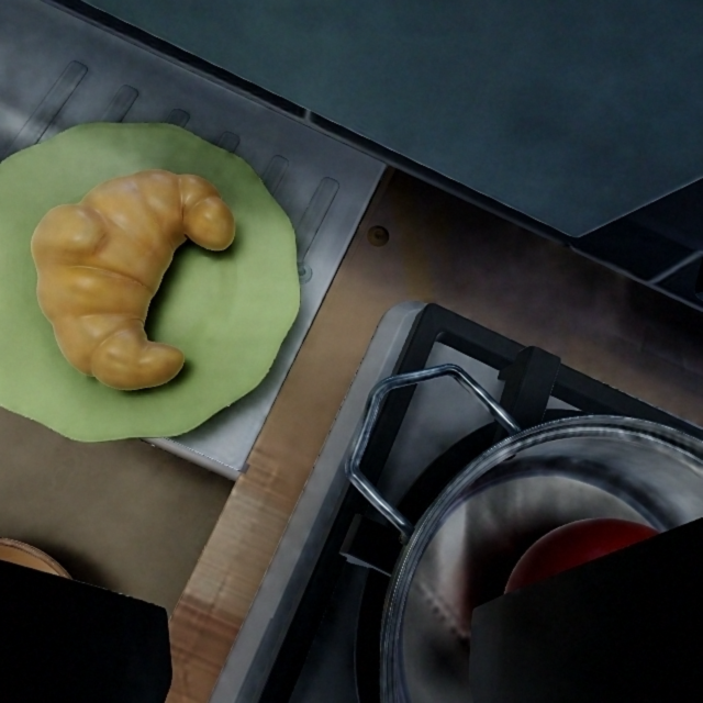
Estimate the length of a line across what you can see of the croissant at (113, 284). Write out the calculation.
Actual size ≈ 5.9 cm
Endpoints: (79, 371), (160, 169)
Size in the image = √((160 - 79)² + (371 - 169)²) = 218 px
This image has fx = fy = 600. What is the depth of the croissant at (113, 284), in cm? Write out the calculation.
Depth = focal length · actual size / size in the image = 600 · 5.9 / 218 = 16.2 cm
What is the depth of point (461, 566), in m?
0.144
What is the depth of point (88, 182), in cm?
17.9
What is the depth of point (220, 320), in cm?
17.6
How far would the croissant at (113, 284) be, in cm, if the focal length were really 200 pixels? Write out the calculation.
Depth = focal length · actual size / size in the image = 200 · 5.9 / 218 = 5.4 cm
